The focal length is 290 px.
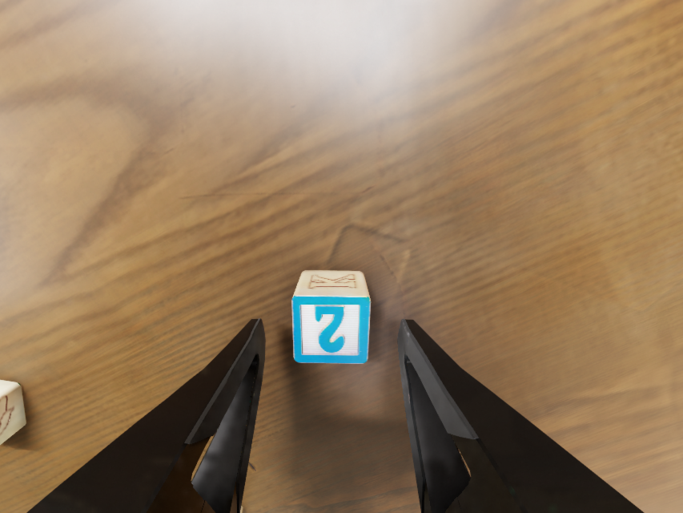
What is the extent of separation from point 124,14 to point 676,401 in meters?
0.317

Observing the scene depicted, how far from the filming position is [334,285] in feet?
0.387

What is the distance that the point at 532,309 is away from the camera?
14.4 centimetres

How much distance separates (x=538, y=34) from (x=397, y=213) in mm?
84

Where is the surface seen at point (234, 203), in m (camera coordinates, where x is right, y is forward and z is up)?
(-0.048, 0.128, 0.024)

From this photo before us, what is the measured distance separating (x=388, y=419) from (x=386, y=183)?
0.128 m

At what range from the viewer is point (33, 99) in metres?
0.115

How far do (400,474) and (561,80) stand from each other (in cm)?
21.4

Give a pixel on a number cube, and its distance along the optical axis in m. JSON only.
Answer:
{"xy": [318, 322], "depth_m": 0.113}

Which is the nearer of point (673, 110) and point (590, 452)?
point (673, 110)

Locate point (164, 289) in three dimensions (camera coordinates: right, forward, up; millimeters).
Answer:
(-87, 139, -16)

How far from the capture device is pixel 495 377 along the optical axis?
0.155 metres

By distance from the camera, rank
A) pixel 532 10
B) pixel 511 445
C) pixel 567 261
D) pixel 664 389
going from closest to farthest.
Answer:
pixel 511 445 → pixel 532 10 → pixel 567 261 → pixel 664 389

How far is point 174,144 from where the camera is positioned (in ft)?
0.396

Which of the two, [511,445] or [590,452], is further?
[590,452]

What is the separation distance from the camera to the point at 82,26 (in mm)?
108

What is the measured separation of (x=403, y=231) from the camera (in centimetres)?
13.2

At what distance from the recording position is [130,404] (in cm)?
15.7
